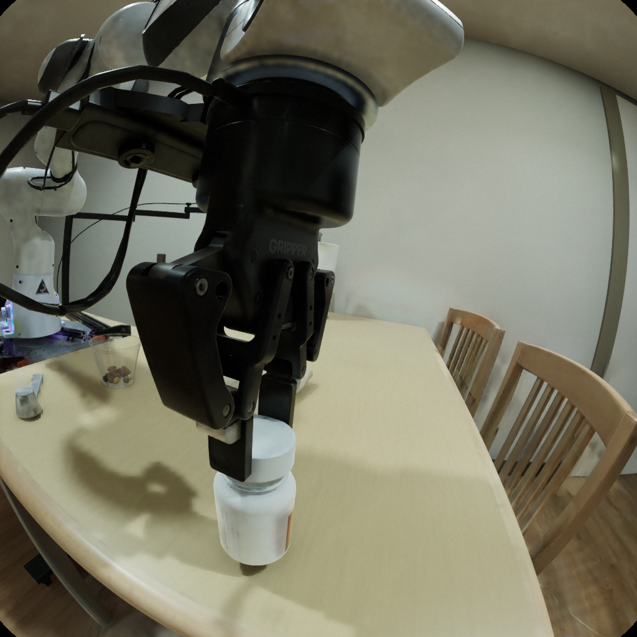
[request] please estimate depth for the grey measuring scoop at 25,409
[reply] About 9.4 inches.
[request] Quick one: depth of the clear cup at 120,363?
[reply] About 14.8 inches.
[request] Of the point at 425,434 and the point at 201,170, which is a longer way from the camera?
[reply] The point at 425,434.
